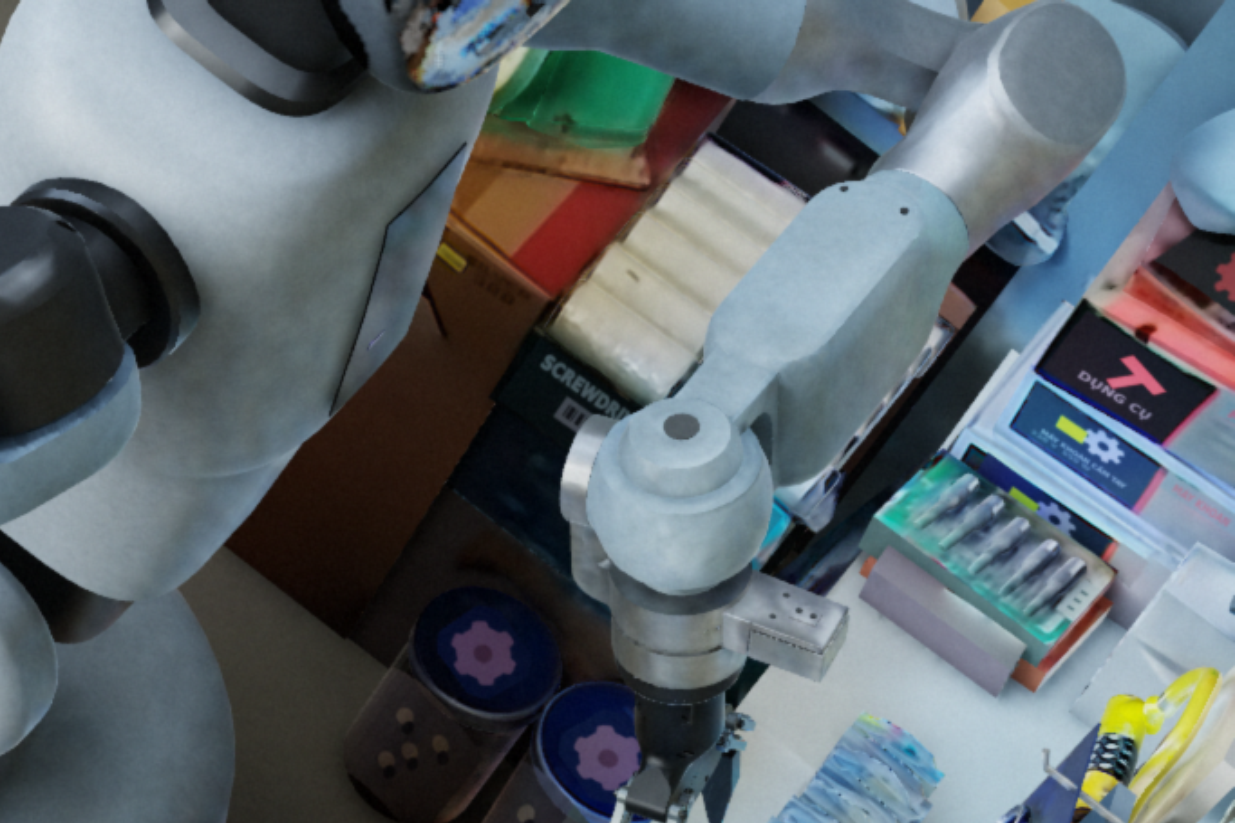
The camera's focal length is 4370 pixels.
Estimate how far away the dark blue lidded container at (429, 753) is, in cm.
309.9
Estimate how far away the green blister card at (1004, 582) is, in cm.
295.0
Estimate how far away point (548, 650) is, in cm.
304.1
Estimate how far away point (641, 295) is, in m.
2.86
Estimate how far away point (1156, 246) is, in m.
2.79
